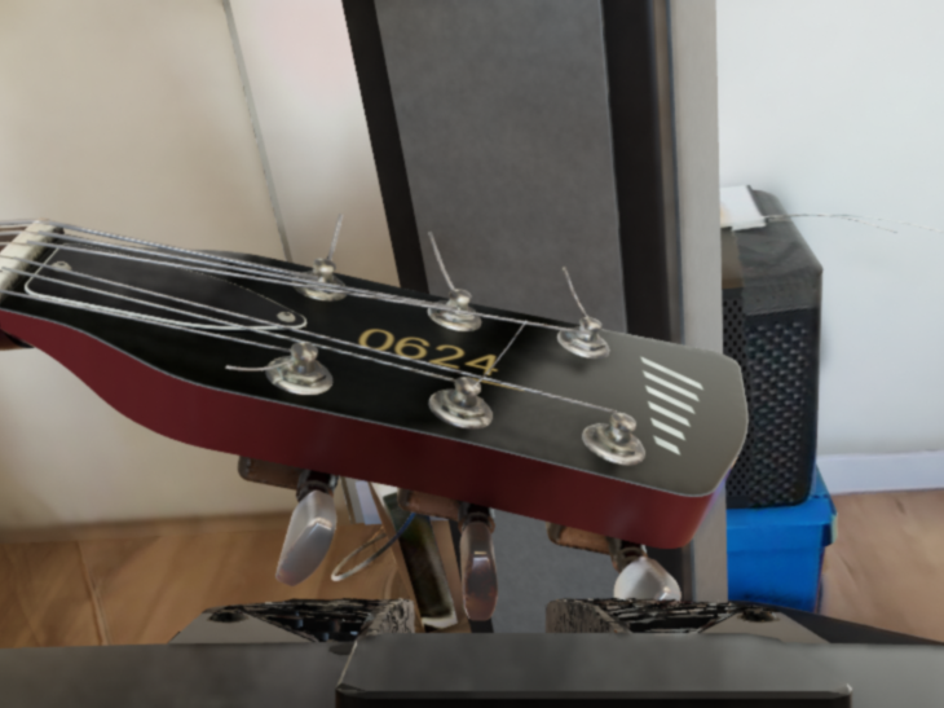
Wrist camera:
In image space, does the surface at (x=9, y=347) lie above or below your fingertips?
above
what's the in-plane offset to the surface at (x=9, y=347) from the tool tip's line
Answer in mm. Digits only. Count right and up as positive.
(-101, 56)
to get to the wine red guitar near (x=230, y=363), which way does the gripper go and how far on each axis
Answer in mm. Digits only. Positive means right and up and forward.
(-52, 53, 14)
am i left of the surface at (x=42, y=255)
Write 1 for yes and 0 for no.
0
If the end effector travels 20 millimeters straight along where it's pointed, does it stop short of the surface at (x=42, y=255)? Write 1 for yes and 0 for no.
1
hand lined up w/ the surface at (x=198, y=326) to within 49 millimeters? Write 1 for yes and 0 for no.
0
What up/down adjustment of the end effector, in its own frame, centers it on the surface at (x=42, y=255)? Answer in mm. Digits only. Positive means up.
79
